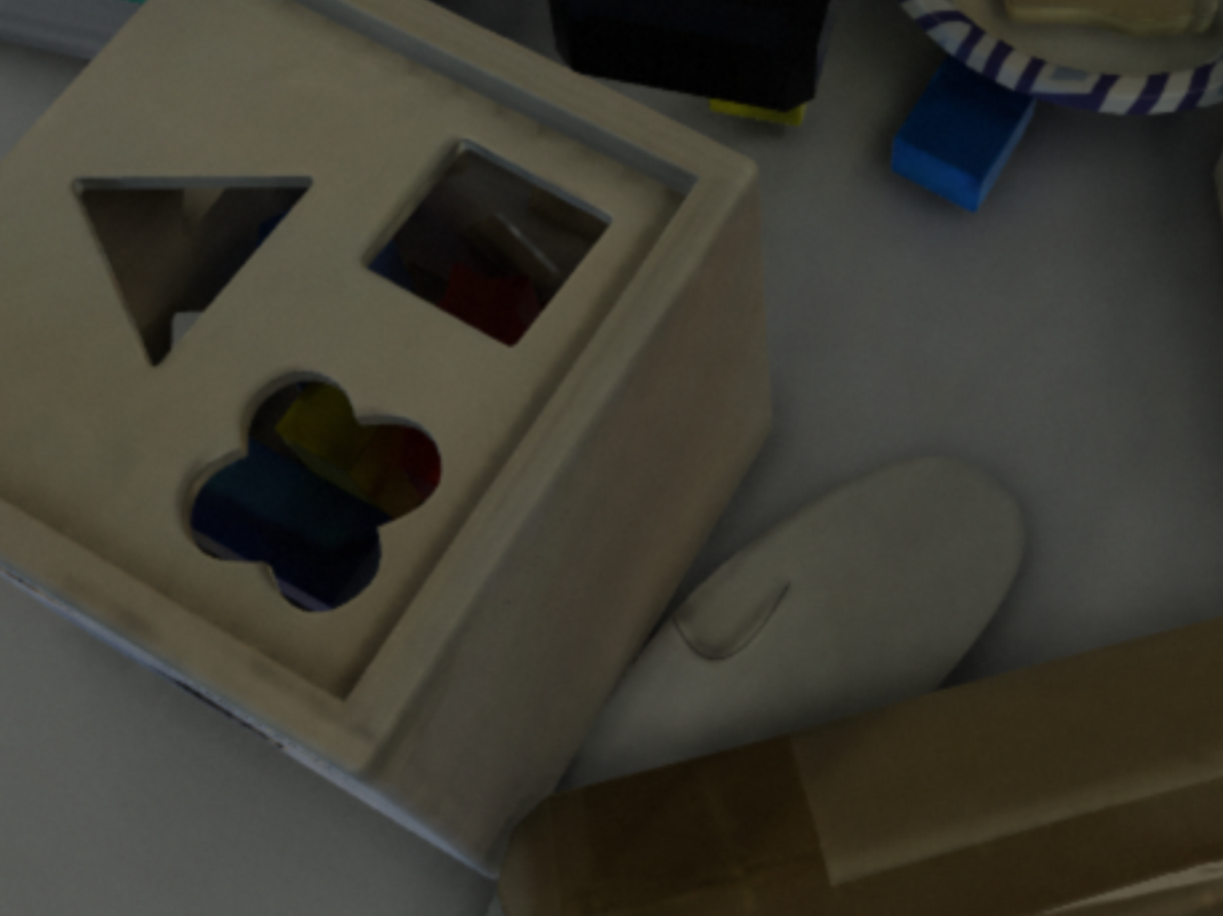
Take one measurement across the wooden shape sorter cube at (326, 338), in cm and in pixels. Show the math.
Actual span ≈ 18.0 cm
Edges: (13, 147), (691, 562)
Apparent span = √((691 - 13)² + (562 - 147)²) = 795 px
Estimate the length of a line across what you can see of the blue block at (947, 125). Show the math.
Actual span ≈ 3.3 cm
Edges: (913, 107), (1009, 158)
Apparent span = √((1009 - 913)² + (158 - 107)²) = 109 px
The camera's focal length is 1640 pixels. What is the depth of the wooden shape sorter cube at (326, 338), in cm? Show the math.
Depth = focal length · actual span / apparent span = 1640 · 18.0 / 795 = 37.1 cm
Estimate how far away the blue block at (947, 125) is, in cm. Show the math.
Depth = focal length · actual span / apparent span = 1640 · 3.3 / 109 = 49.7 cm
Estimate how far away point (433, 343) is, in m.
0.324
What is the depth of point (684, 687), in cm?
41.5
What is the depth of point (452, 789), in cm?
32.7
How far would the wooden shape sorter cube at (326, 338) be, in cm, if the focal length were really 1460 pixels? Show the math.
Depth = focal length · actual span / apparent span = 1460 · 18.0 / 795 = 33.1 cm
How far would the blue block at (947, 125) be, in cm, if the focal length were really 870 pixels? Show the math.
Depth = focal length · actual span / apparent span = 870 · 3.3 / 109 = 26.3 cm
